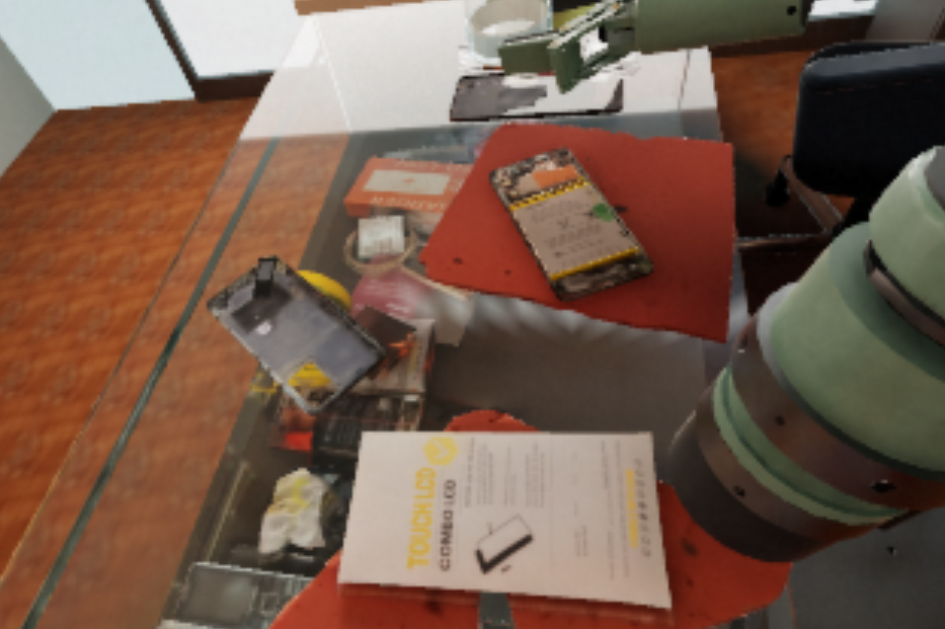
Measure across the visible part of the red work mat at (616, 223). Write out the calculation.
Real size ≈ 22.0 cm
Opposite edges: (455, 195), (734, 245)
Size in pixels = √((734 − 455)² + (245 − 195)²) = 283 px
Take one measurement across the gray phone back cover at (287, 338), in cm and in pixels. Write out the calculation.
Real size ≈ 7.7 cm
Opposite edges: (261, 365), (329, 298)
Size in pixels = √((329 − 261)² + (365 − 298)²) = 95 px
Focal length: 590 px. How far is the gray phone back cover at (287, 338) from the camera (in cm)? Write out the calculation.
Depth = focal length × real size ÷ size in pixels = 590 × 7.7 ÷ 95 = 47.8 cm
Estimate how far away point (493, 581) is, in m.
0.314
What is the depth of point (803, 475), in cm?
18.1
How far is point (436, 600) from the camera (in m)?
0.324
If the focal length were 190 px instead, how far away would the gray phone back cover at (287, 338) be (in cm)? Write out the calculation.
Depth = focal length × real size ÷ size in pixels = 190 × 7.7 ÷ 95 = 15.4 cm
